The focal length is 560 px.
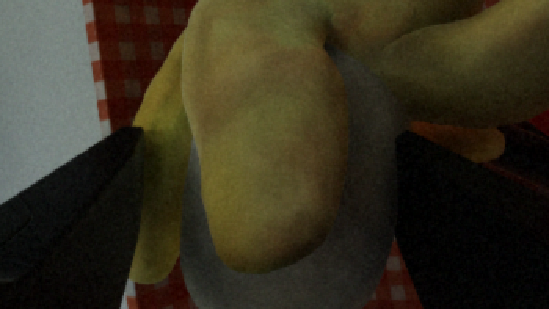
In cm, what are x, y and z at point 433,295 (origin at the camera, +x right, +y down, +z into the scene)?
(2.5, 2.2, 9.3)

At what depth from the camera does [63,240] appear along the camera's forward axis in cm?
6.3

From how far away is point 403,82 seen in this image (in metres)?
0.101

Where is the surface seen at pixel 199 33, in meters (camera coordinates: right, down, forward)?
(-0.012, -0.019, 0.087)

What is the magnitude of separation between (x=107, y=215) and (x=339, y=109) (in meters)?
0.036

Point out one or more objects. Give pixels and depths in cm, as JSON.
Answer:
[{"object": "banana plush", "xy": [278, 192], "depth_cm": 5.9}]

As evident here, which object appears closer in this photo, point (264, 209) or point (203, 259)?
point (264, 209)

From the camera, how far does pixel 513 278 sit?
0.240ft

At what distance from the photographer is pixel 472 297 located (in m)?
0.082

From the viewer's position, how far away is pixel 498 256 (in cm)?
7.6

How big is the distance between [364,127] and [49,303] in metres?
0.059

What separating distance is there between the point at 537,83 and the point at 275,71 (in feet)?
0.158

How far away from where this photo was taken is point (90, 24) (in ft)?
0.473

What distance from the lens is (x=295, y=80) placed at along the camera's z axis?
70mm

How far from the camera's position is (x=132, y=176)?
0.091 m

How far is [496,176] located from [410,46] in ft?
0.084

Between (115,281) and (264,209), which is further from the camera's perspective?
(115,281)
